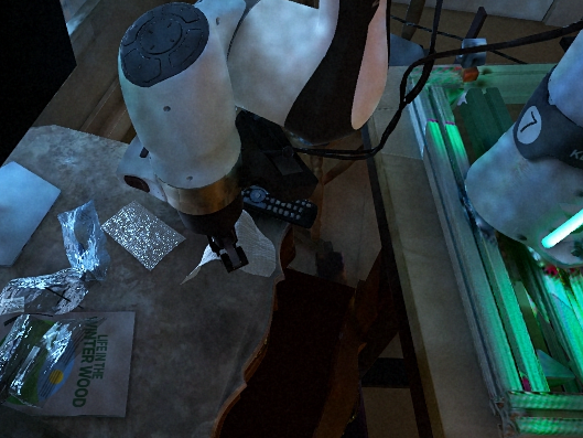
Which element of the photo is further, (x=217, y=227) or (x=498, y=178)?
(x=498, y=178)

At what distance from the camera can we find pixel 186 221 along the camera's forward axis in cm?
49.0

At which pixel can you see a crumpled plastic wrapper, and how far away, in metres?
[84, 227], 0.721 metres

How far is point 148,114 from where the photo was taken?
1.098ft

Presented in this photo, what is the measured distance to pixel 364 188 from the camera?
1.573 m

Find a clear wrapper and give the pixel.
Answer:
(49,367)

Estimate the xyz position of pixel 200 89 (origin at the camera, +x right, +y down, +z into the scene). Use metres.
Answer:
(-0.067, -0.093, 0.330)

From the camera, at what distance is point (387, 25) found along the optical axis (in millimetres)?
374

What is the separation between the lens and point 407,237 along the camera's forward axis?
61.9 centimetres

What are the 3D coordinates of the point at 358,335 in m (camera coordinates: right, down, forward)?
(0.110, 0.207, 0.855)

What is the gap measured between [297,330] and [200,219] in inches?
20.46

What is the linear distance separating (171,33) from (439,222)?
433 millimetres

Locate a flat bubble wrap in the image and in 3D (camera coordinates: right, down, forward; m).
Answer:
[149, 237], at (-0.240, 0.031, 0.744)

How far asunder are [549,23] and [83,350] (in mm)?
2179

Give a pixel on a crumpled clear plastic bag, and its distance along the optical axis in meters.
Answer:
[31,329], 0.593 meters

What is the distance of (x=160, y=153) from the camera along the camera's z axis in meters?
0.373

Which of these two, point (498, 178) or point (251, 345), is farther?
point (251, 345)

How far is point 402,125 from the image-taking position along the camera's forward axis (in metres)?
0.731

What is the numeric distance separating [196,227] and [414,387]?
0.317 metres

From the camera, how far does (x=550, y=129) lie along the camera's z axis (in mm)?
474

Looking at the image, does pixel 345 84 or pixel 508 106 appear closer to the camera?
pixel 345 84
